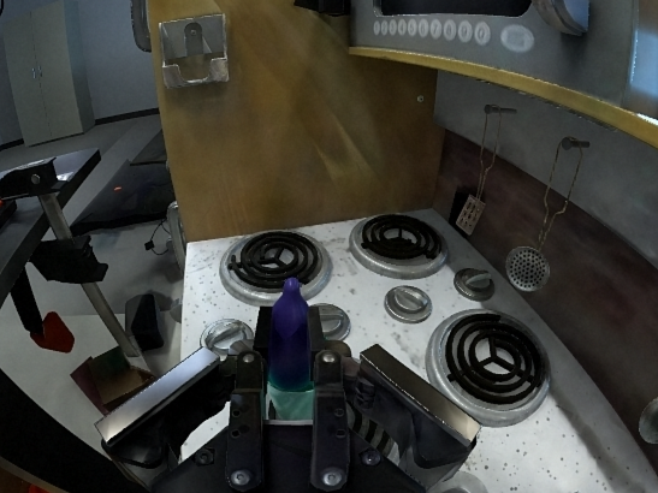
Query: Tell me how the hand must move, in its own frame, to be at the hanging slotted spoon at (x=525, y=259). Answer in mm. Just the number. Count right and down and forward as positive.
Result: [220, 12, 77]
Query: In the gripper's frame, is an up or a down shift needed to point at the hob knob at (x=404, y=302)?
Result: down
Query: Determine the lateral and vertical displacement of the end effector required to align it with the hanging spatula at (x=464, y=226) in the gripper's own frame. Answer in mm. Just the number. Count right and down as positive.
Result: [194, 12]
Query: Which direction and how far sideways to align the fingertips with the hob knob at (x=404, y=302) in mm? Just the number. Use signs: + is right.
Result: 116
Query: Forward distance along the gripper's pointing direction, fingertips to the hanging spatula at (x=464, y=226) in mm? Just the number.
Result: 161
